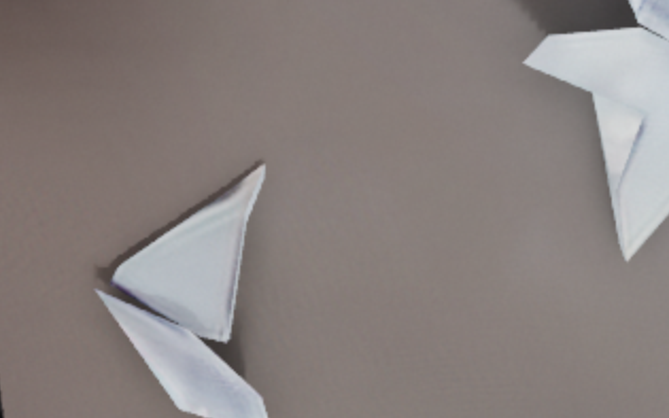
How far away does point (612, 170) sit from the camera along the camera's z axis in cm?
26.9

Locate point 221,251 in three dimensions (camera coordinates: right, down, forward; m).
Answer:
(-0.031, 0.012, 0.269)

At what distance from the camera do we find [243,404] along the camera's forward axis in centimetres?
26.8

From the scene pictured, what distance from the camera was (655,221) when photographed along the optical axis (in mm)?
278

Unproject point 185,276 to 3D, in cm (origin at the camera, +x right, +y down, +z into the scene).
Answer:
(-4.1, 1.9, 27.0)

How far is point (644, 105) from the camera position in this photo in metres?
0.255

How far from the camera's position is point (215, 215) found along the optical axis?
269mm

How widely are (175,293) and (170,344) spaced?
1.4 centimetres

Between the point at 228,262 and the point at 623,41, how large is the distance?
0.113 m

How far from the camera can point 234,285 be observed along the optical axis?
26.9 centimetres

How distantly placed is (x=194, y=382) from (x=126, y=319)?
26mm

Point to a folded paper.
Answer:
[170, 272]

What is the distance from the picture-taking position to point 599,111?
266mm

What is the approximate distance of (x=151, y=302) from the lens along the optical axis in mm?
272
